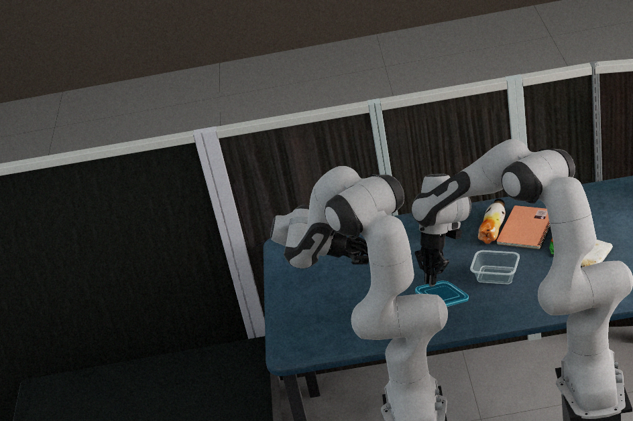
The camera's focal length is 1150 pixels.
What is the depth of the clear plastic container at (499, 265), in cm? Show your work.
Actual span ~ 14.4 cm
Edges: (471, 265), (516, 268)
Apparent span = sqrt((516 - 471)**2 + (268 - 265)**2) = 45 px
Depth = focal length * actual span / apparent span = 1150 * 14.4 / 45 = 368.0 cm
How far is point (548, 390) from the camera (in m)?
4.254
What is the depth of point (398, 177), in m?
4.015
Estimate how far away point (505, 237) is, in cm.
382.5
